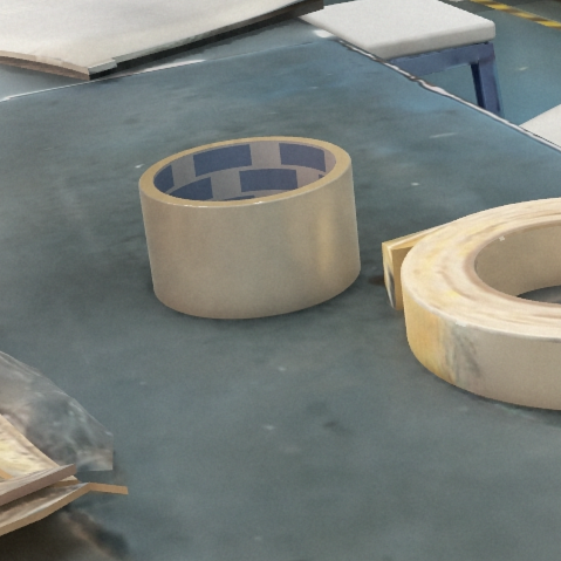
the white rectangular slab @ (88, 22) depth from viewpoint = 1.006 m
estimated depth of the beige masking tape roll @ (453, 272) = 0.499 m
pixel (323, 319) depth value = 0.537 m
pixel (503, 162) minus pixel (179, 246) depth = 0.145 m
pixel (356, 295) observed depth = 0.554 m
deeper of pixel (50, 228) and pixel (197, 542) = pixel (50, 228)
